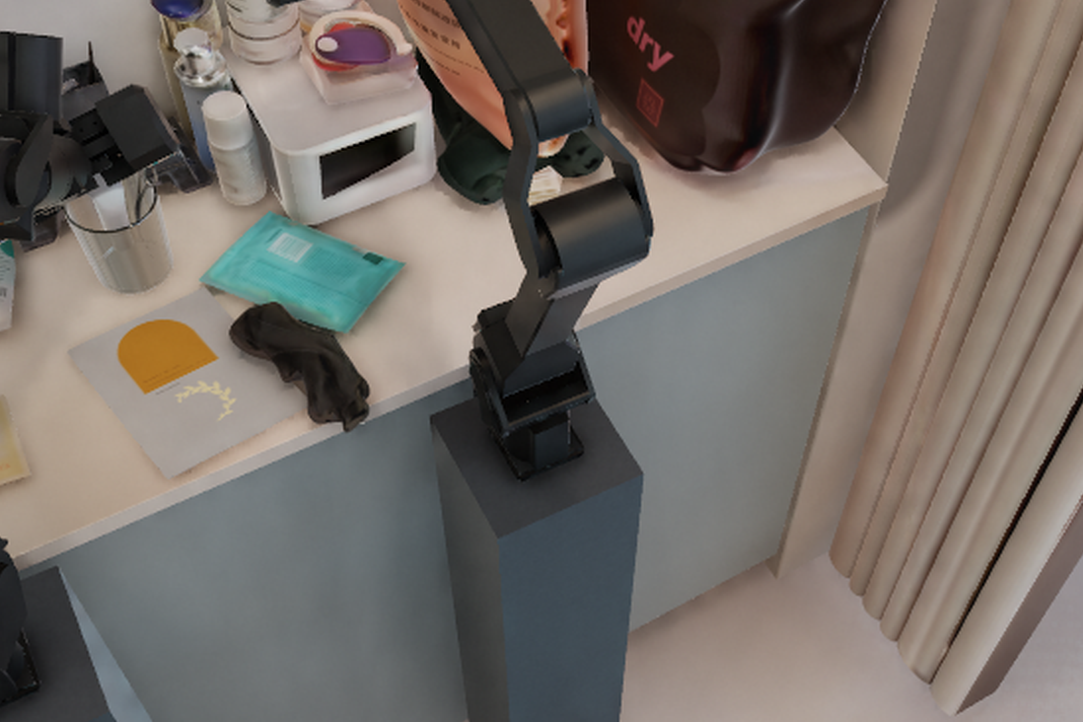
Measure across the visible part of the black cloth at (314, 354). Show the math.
True span ≈ 5.8 cm
Endpoints: (287, 382), (334, 335)
Apparent span = √((334 − 287)² + (382 − 335)²) = 66 px
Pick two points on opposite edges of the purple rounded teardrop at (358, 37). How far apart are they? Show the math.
True span ≈ 8.6 cm
Endpoints: (309, 37), (403, 37)
Apparent span = 403 − 309 = 94 px
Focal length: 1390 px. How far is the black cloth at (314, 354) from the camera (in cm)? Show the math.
Depth = focal length × true span ÷ apparent span = 1390 × 5.8 ÷ 66 = 122.2 cm
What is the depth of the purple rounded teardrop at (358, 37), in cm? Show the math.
Depth = focal length × true span ÷ apparent span = 1390 × 8.6 ÷ 94 = 127.2 cm
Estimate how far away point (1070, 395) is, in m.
1.464
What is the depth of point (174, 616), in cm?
131.9
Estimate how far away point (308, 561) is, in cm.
138.0
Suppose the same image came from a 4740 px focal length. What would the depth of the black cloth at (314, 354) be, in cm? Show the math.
Depth = focal length × true span ÷ apparent span = 4740 × 5.8 ÷ 66 = 416.5 cm
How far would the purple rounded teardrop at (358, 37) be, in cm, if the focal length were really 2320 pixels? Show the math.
Depth = focal length × true span ÷ apparent span = 2320 × 8.6 ÷ 94 = 212.3 cm
